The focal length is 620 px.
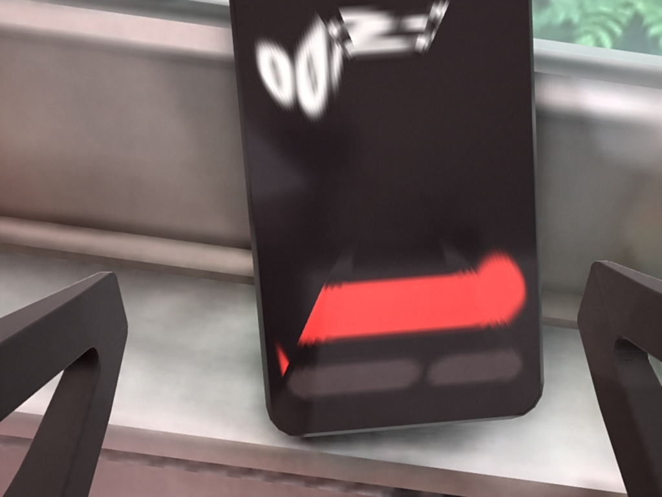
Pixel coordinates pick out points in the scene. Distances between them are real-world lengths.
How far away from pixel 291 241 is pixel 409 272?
0.030m

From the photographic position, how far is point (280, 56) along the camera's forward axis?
145 mm

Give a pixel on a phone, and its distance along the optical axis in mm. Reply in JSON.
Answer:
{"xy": [441, 136], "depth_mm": 149}

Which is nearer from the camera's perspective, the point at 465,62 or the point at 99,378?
the point at 99,378

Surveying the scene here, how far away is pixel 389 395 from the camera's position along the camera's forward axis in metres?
0.156

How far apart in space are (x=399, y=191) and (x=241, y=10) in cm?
5.7

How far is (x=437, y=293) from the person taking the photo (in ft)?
0.504

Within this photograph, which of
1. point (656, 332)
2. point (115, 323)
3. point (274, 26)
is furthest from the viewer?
point (274, 26)

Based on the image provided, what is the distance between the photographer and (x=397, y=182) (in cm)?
15.0

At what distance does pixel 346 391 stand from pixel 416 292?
31 millimetres

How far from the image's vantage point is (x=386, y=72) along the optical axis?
0.147 metres

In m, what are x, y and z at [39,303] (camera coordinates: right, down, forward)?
(-0.044, 0.008, 0.092)

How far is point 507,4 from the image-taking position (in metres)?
0.146

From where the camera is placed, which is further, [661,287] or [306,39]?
[306,39]

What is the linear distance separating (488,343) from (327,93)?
74 mm

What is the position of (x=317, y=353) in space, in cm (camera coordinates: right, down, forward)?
(-0.3, 2.6, 15.4)

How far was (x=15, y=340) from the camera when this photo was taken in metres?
0.079

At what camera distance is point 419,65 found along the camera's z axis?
0.481ft
